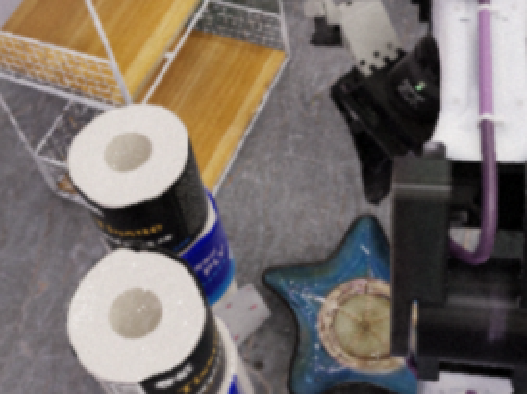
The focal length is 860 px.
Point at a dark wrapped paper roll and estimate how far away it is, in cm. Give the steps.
Location: (179, 360)
Edges: (84, 369), (209, 307)
Span in the image = sqrt((209 - 84)^2 + (369 - 307)^2) = 140 px
True span ≈ 9.5 cm
Depth = focal length * true span / span in the image = 860 * 9.5 / 140 = 58.4 cm
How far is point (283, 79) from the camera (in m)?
1.121
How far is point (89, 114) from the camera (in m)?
1.114
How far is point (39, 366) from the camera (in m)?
0.961
